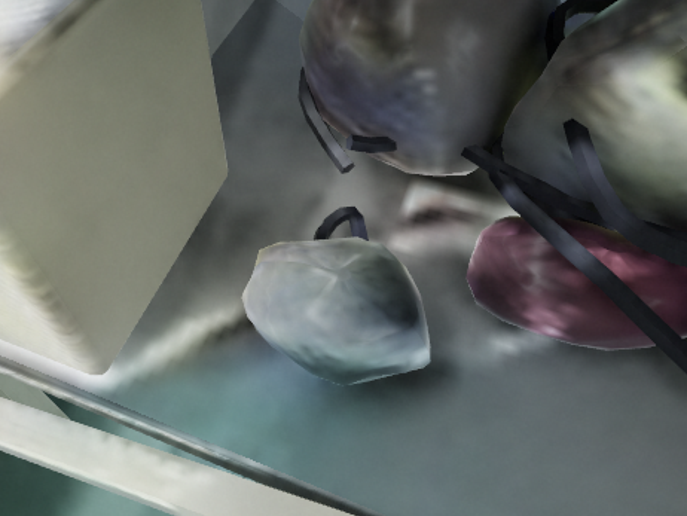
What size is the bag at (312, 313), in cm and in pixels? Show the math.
Real size ≈ 5.9 cm
Edges: (254, 325), (419, 292)
Apparent size = sqrt((419 - 254)^2 + (325 - 292)^2) = 168 px
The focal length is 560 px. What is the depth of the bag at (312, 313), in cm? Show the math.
Depth = focal length * real size / apparent size = 560 * 5.9 / 168 = 19.7 cm
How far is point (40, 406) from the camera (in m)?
0.66
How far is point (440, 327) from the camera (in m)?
0.23
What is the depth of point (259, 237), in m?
0.27
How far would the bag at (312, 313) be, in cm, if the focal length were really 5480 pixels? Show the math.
Depth = focal length * real size / apparent size = 5480 * 5.9 / 168 = 192.5 cm
